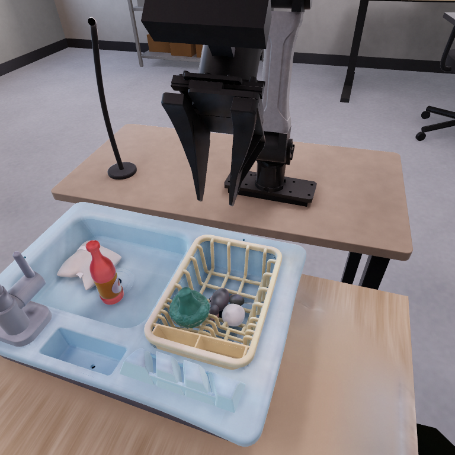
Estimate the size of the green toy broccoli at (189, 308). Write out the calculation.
Real size ≈ 4.6 cm
Opposite edges: (181, 326), (198, 292)
Apparent size = sqrt((198 - 181)^2 + (326 - 292)^2) = 38 px
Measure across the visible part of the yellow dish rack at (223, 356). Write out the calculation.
Real size ≈ 13.0 cm
Opposite edges: (168, 284), (267, 313)
Apparent size = sqrt((267 - 168)^2 + (313 - 284)^2) = 103 px
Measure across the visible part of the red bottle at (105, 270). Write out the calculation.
Real size ≈ 3.3 cm
Opposite edges: (91, 277), (114, 267)
Apparent size = sqrt((114 - 91)^2 + (277 - 267)^2) = 25 px
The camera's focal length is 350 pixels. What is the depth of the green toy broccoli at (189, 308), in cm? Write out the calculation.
Distance = focal length * real size / apparent size = 350 * 4.6 / 38 = 42.4 cm
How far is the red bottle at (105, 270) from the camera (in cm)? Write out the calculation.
Distance = focal length * real size / apparent size = 350 * 3.3 / 25 = 46.2 cm
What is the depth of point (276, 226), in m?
0.710
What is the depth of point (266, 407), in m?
0.343
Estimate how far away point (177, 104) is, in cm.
29.5
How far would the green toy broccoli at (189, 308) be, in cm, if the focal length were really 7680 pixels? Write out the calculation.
Distance = focal length * real size / apparent size = 7680 * 4.6 / 38 = 929.7 cm
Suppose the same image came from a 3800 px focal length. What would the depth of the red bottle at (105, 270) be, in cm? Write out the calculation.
Distance = focal length * real size / apparent size = 3800 * 3.3 / 25 = 501.6 cm
